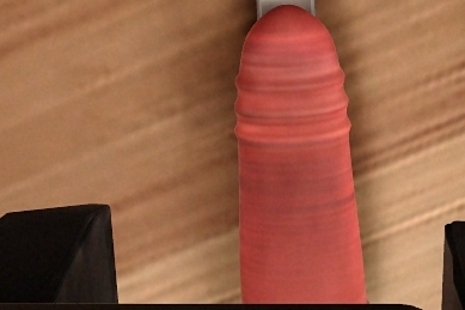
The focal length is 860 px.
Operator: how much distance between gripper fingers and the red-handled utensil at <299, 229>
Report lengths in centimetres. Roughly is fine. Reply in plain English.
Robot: The gap is 2 centimetres.
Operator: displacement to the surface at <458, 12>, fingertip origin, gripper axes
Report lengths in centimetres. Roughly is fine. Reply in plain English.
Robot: Estimate: 3 centimetres to the right, 3 centimetres up and 4 centimetres forward.
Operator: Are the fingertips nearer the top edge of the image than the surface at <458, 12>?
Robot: No.
